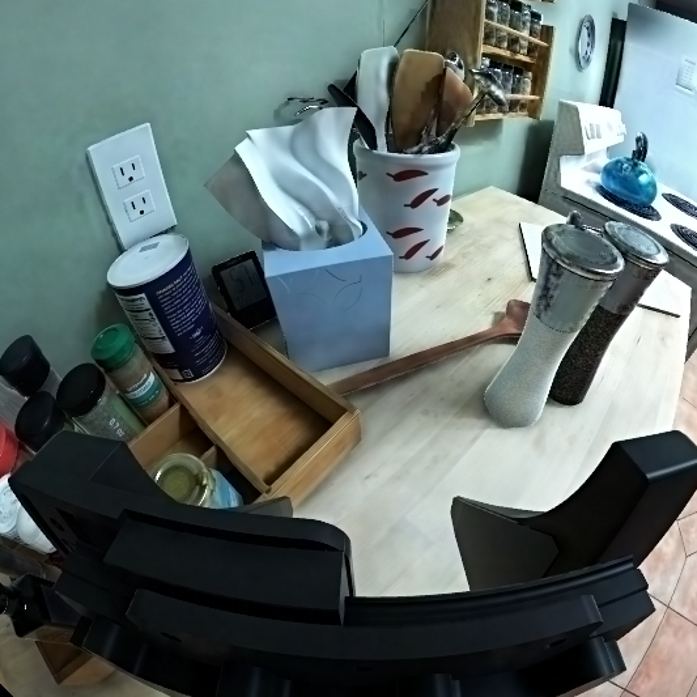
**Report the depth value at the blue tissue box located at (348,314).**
~32.4 cm

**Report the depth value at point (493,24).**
~32.8 cm

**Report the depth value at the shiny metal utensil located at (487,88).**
~31.9 cm

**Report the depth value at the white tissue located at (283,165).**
~25.8 cm

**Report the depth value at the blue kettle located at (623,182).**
~67.4 cm

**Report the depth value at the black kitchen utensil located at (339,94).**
~29.4 cm

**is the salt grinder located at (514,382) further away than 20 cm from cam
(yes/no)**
Yes

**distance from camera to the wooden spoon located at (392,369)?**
~35.3 cm

